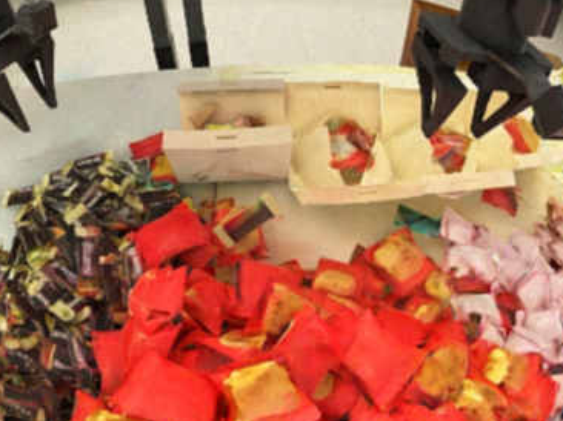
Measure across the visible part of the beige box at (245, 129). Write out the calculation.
Real size ≈ 12.6 cm
Opposite edges: (163, 133), (292, 128)
Size in the image = √((292 - 163)² + (133 - 128)²) = 129 px
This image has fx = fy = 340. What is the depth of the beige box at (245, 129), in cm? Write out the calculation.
Depth = focal length × real size / size in the image = 340 × 12.6 / 129 = 33.2 cm
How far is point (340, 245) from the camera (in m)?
0.35
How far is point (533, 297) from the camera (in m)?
0.27
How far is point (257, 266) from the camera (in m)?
0.29
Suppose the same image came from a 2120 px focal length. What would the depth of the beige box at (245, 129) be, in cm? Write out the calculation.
Depth = focal length × real size / size in the image = 2120 × 12.6 / 129 = 207.1 cm
